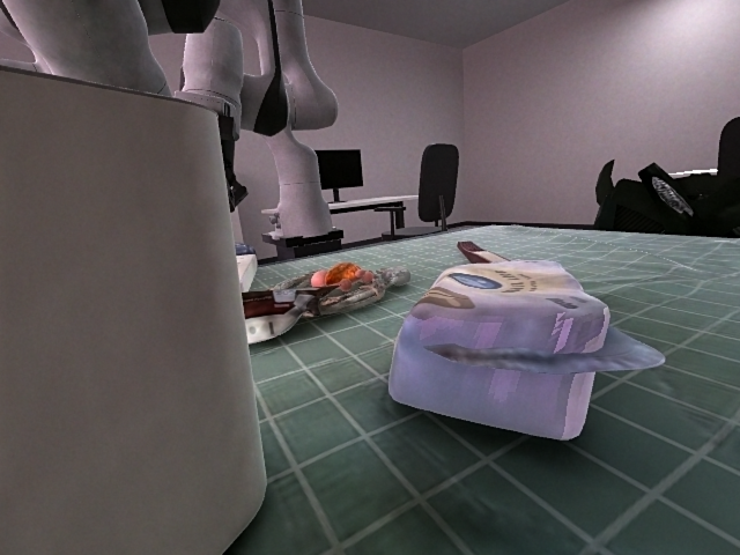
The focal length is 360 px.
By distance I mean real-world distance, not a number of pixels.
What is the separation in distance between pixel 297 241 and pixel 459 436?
31.73 inches

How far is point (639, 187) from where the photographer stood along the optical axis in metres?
0.740

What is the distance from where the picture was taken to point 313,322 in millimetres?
369

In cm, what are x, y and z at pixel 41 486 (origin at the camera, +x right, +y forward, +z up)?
(-7.5, 8.1, -4.7)

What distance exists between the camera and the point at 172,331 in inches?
4.19

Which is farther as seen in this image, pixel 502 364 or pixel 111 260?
pixel 502 364

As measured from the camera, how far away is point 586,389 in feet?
0.532

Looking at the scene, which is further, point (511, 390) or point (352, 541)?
point (511, 390)

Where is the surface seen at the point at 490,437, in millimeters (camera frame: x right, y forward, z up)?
(62, 183, -82)

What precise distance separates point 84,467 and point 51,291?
0.147ft

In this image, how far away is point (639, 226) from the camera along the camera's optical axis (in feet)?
2.613

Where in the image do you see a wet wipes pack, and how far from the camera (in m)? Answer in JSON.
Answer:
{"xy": [473, 324], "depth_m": 0.169}

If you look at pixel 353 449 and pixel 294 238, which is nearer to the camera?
pixel 353 449

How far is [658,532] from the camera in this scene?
129 mm

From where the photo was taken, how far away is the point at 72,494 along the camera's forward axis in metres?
0.087

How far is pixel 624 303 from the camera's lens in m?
0.345

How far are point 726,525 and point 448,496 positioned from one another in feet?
0.323

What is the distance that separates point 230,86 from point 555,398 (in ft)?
1.991

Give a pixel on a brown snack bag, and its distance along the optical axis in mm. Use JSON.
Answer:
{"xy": [272, 318], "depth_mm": 328}
